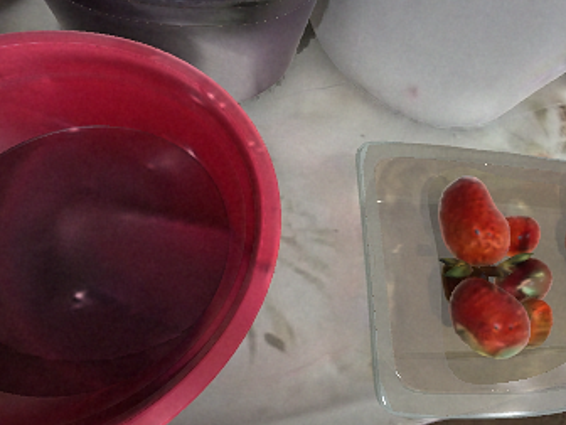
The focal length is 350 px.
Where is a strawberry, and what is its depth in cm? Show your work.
Pixel: (477, 230)
Opposite edges: (441, 197), (496, 276)
Span in pixels = √((496 - 441)² + (276 - 197)²) = 96 px
Real span ≈ 4.2 cm
Distance from the camera = focal length · real span / span in pixels = 350 · 4.2 / 96 = 15.3 cm
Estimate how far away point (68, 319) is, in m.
0.097
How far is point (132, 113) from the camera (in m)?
0.115
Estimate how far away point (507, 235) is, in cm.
15.7
